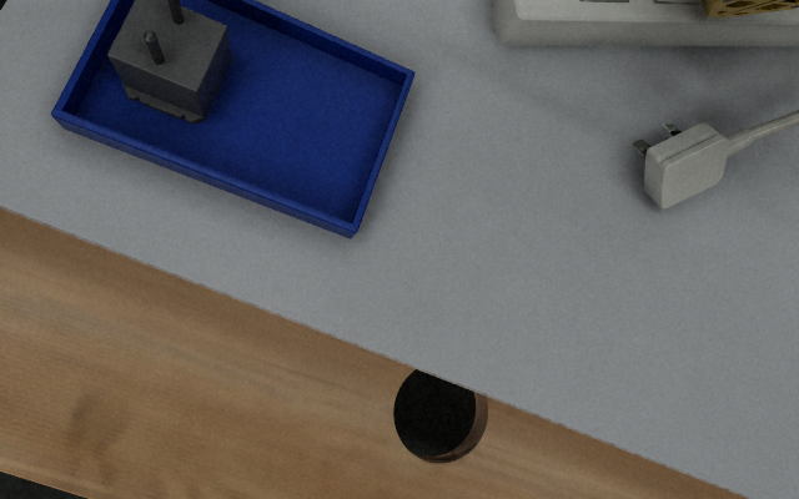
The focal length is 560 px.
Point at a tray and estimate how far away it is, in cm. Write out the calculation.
Location: (311, 105)
Opposite edges: (201, 181), (268, 6)
Span in the image = sqrt((268 - 201)^2 + (181 - 6)^2) = 187 px
Real span: about 8.6 cm
Distance from the camera = focal length * real span / span in the image = 560 * 8.6 / 187 = 25.8 cm
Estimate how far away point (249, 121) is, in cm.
25.3
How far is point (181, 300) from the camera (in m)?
0.26
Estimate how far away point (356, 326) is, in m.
0.25
